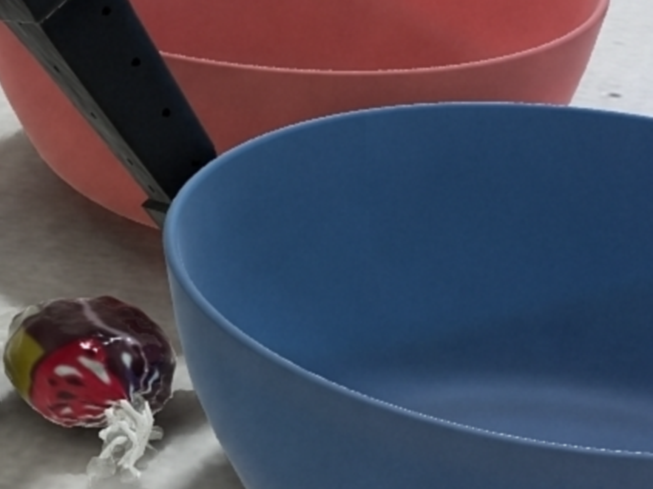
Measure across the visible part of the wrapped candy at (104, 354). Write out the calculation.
True span: about 2.5 cm
Edges: (40, 412), (148, 317)
Span in the image = sqrt((148 - 40)^2 + (412 - 317)^2) = 144 px
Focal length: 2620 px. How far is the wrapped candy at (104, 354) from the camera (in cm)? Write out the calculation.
Depth = focal length * true span / span in the image = 2620 * 2.5 / 144 = 45.5 cm
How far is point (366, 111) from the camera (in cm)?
44.1
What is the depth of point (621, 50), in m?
0.617
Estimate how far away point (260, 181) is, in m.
0.428
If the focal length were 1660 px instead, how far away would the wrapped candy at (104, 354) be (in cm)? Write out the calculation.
Depth = focal length * true span / span in the image = 1660 * 2.5 / 144 = 28.8 cm
